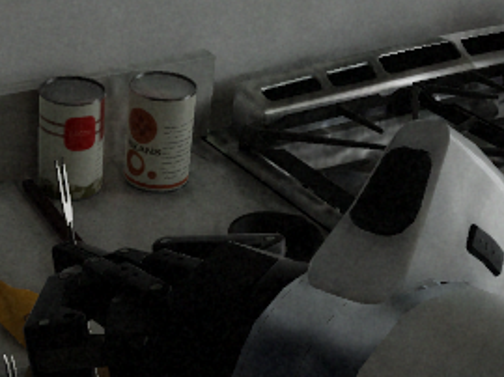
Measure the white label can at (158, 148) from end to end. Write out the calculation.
True span ≈ 13.4 cm
Edges: (155, 193), (164, 71)
Span in the image = sqrt((164 - 155)^2 + (193 - 71)^2) = 122 px
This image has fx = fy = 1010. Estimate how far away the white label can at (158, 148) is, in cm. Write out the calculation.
Depth = focal length * true span / span in the image = 1010 * 13.4 / 122 = 110.9 cm
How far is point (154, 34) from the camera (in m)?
1.137
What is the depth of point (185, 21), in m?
1.152
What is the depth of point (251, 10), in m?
1.195
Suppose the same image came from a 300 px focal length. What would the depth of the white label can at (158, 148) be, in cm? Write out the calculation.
Depth = focal length * true span / span in the image = 300 * 13.4 / 122 = 33.0 cm
